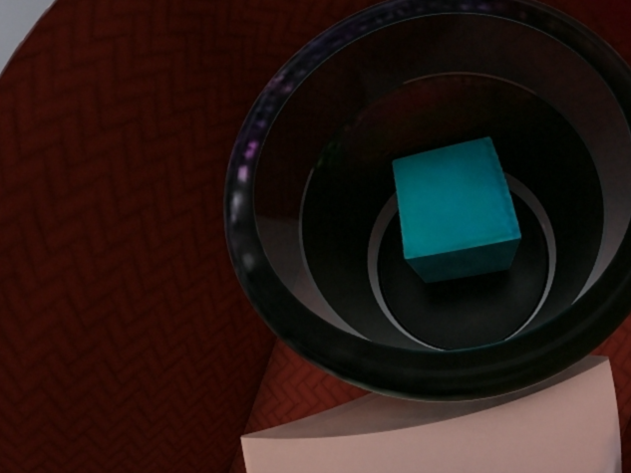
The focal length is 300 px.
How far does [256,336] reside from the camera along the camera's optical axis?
0.483 ft

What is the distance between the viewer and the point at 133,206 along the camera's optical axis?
0.084m

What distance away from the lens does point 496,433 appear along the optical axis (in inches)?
1.16

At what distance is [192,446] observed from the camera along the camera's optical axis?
0.119 meters

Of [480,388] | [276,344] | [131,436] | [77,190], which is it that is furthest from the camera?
[276,344]

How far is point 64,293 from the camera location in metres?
0.068

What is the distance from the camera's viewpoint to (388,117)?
9.7 centimetres

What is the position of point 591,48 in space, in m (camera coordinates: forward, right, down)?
(0.030, 0.051, -0.035)

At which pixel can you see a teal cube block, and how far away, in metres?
[445, 198], 0.093 metres

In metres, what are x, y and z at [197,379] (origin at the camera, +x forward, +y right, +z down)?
(0.119, -0.054, 0.066)

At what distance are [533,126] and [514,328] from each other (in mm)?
80

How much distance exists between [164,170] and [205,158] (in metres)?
0.018

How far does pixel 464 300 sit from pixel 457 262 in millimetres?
31

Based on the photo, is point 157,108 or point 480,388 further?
point 157,108

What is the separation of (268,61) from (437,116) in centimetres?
7.2

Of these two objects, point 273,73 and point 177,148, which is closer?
point 177,148

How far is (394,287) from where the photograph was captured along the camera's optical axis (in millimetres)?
136

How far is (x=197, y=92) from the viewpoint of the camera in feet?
0.300
